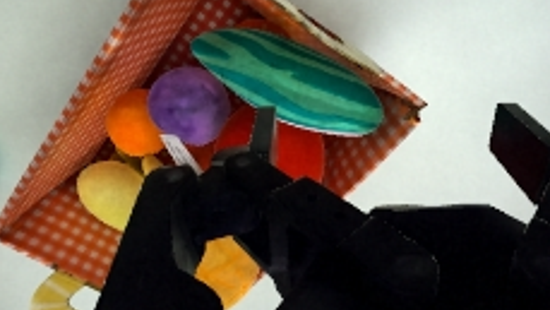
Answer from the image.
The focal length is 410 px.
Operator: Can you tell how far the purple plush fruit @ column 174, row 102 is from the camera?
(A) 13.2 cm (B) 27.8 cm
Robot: B
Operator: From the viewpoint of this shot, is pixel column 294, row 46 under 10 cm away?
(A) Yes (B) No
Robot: B
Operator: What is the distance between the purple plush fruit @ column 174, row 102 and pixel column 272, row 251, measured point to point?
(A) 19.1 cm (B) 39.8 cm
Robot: A
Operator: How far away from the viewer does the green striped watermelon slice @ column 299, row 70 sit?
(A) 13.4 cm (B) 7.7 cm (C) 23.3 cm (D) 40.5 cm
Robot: C
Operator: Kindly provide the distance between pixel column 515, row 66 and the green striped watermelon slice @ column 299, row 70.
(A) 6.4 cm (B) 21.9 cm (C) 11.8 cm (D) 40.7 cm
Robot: B
